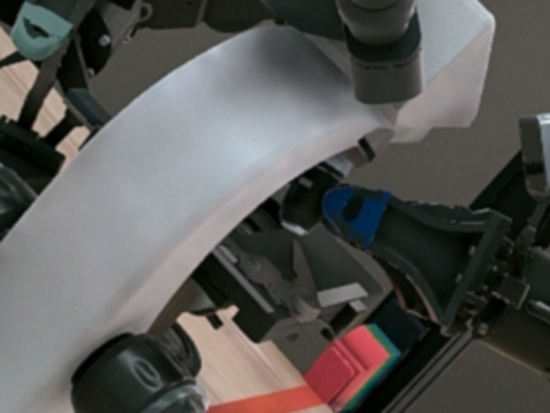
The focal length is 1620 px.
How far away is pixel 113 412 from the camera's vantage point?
74.1 centimetres

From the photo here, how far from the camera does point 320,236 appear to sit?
35.87 inches

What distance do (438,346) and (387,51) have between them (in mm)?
530

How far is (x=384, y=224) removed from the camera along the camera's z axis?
0.801 metres

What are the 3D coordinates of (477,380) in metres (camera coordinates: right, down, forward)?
(0.223, 0.191, 1.772)

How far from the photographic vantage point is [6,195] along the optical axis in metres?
0.780

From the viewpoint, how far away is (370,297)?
0.895 m

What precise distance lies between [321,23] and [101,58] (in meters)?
0.204

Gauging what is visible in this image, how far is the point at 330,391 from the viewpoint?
1.181 metres

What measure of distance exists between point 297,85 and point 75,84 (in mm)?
219

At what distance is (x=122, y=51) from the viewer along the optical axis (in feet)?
6.619

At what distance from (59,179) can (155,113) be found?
0.054 metres

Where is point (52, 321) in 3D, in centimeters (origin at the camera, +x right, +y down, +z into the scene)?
(-10.2, 5.3, 74.7)

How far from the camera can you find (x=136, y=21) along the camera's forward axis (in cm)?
97.9

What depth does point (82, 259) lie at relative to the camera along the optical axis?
2.431 feet

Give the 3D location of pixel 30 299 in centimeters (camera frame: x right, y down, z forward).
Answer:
(-11.3, 4.3, 75.2)
